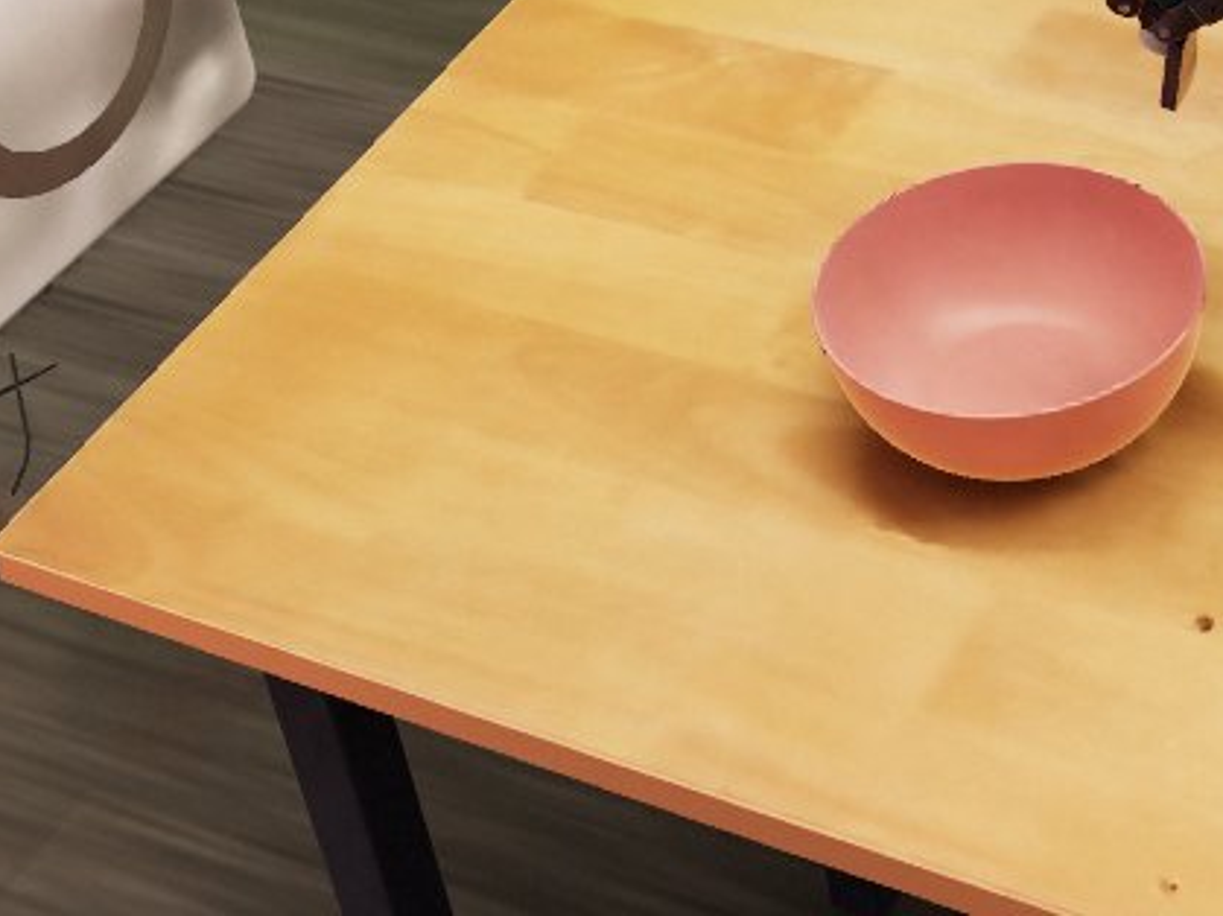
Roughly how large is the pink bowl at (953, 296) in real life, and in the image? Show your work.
True span ≈ 16.8 cm
Edge pixels: (812, 320), (1202, 320)
Span in pixels = 1202 - 812 = 390 px
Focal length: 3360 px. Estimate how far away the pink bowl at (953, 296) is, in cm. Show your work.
Depth = focal length · true span / span in pixels = 3360 · 16.8 / 390 = 144.7 cm
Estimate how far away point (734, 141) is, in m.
1.67
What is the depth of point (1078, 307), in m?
1.51
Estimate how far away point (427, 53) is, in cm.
309.1
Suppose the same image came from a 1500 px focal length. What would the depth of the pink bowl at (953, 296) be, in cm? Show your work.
Depth = focal length · true span / span in pixels = 1500 · 16.8 / 390 = 64.6 cm
